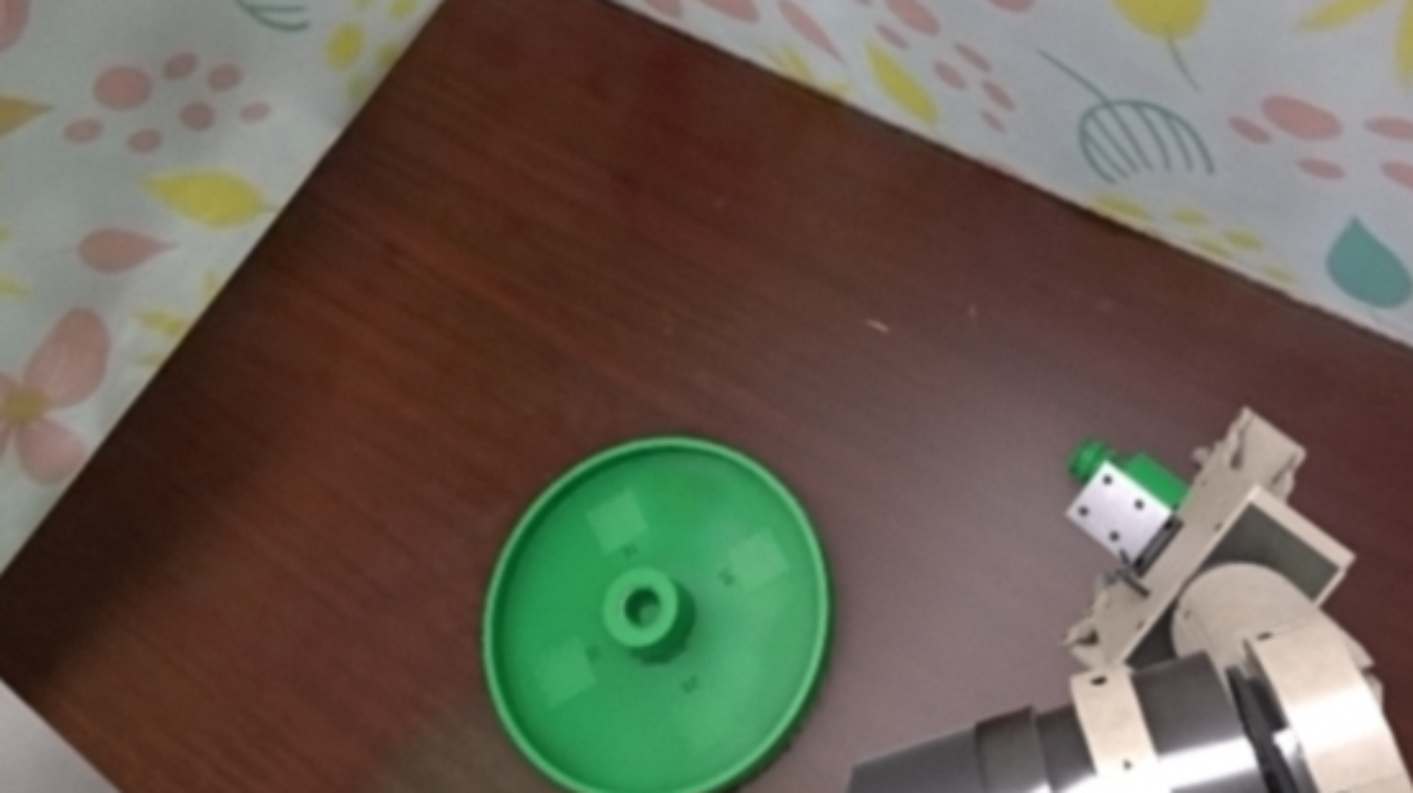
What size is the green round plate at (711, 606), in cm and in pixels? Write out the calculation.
Physical span ≈ 20.6 cm
Edge pixels: (528, 756), (790, 494)
Span in pixels = √((790 − 528)² + (756 − 494)²) = 371 px
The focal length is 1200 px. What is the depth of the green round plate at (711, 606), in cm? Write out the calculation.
Depth = focal length × physical span ÷ span in pixels = 1200 × 20.6 ÷ 371 = 66.6 cm
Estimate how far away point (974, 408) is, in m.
0.702
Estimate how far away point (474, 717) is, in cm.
69.9
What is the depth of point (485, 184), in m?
0.838
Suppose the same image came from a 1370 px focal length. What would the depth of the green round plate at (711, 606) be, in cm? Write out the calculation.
Depth = focal length × physical span ÷ span in pixels = 1370 × 20.6 ÷ 371 = 76.1 cm
